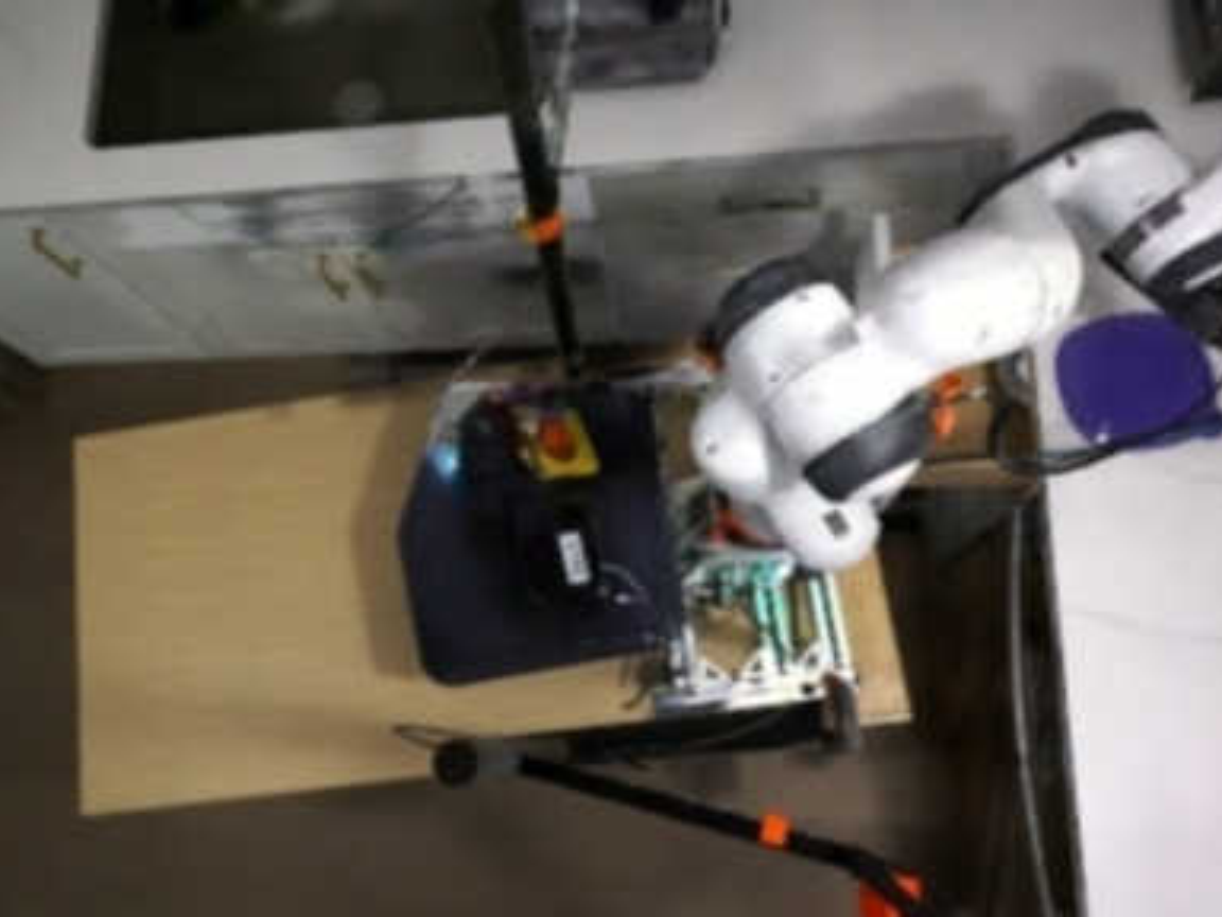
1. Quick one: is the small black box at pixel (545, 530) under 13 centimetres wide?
yes
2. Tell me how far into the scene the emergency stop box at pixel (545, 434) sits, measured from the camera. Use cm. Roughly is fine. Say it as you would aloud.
one hundred forty-two centimetres
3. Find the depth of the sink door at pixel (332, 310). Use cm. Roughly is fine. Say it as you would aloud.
two hundred twenty-six centimetres
